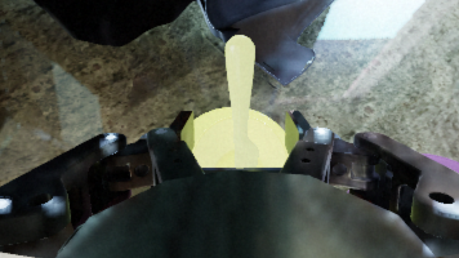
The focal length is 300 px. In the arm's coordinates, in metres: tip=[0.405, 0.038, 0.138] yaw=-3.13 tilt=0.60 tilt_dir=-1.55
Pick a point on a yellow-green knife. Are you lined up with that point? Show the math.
Yellow-green knife: pixel (235, 49)
Going straight down, the gripper lands at: (240, 156)
Error right in the picture ≈ -0.004 m
Error up in the picture ≈ 0.059 m
Picture right, in the arm's axes = (cos(yaw), sin(yaw)) = (cos(-3.13), sin(-3.13)) = (-1.000, -0.012)
Picture up, in the arm's axes = (-sin(yaw), cos(yaw)) = (0.012, -1.000)
Move = error right × picture right + error up × picture up = -0.004 × (-1.000, -0.012) + 0.059 × (0.012, -1.000) = (0.005, -0.059) m
Goal = tip + move = (0.405, 0.038) + (0.005, -0.059) = (0.410, -0.021) m
Distance to move = √(0.005² + (-0.059)²) = 0.059 m
Lined up (within 0.02 m)? 0.059 ≥ 0.02, so no
